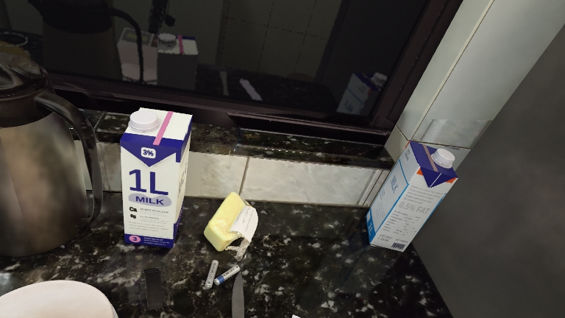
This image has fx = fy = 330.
The z-distance from the camera to the black battery cover at pixel (155, 289) is 0.465 meters.
The wrapped yellow block is approximately 0.071 meters in width.
